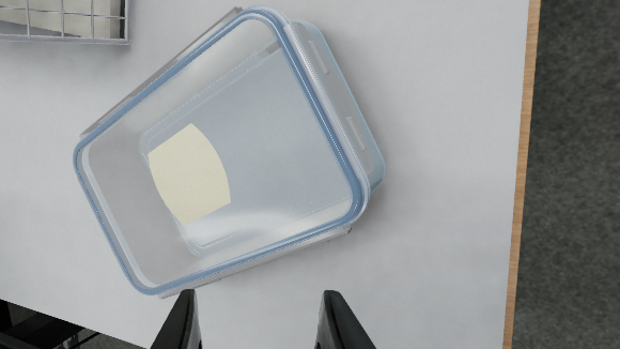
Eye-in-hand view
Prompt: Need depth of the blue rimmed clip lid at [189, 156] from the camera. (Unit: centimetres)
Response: ~26.3 centimetres

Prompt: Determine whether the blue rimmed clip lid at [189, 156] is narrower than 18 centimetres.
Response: yes

